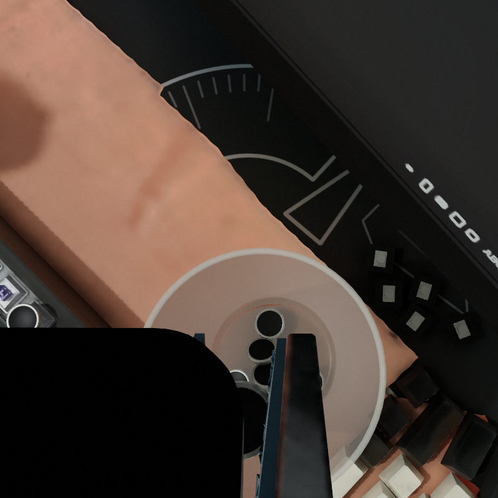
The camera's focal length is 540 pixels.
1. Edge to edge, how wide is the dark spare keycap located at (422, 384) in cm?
About 1.8 centimetres.
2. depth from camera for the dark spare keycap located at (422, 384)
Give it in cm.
About 28.4 centimetres.
